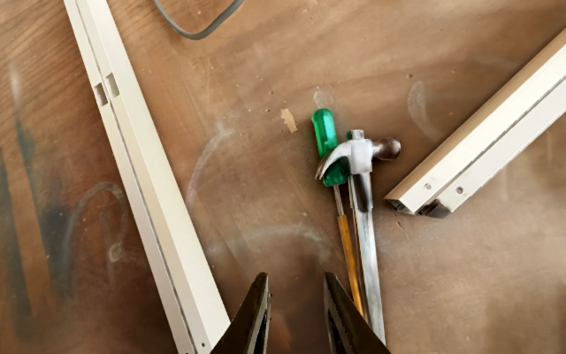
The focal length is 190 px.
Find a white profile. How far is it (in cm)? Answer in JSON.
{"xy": [98, 26], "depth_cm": 27.9}
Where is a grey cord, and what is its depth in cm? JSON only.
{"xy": [200, 34], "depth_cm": 26.3}
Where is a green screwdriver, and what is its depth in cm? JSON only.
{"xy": [335, 174], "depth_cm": 20.6}
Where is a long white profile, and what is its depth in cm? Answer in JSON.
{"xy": [453, 190], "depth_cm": 16.8}
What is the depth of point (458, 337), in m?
0.190
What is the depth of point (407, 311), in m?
0.201
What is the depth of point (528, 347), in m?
0.180
